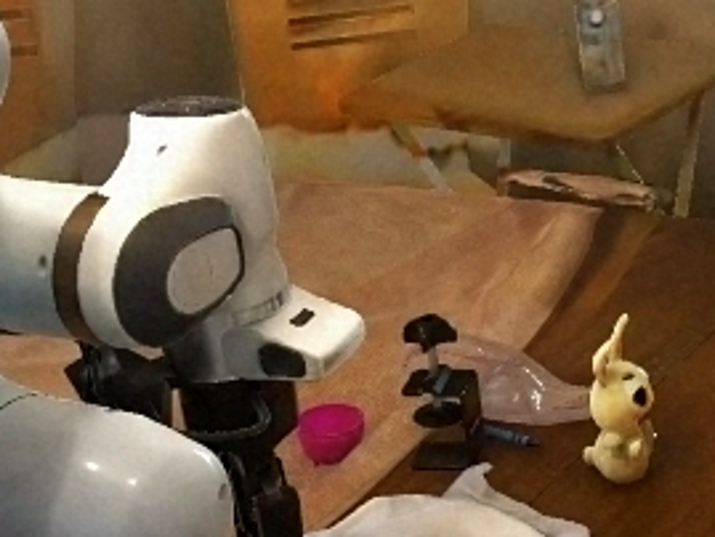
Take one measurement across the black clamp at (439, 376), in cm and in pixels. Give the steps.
Actual size ≈ 13.3 cm
Opposite edges: (432, 313), (450, 470)
Size in the image = sqrt((450 - 432)^2 + (470 - 313)^2) = 158 px
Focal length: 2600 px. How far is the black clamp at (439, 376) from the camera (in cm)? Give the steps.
Distance from the camera = focal length * actual size / size in the image = 2600 * 13.3 / 158 = 218.9 cm
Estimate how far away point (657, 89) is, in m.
3.14
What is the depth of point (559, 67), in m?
3.25
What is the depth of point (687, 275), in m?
2.49
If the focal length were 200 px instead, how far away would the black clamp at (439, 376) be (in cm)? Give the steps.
Distance from the camera = focal length * actual size / size in the image = 200 * 13.3 / 158 = 16.8 cm
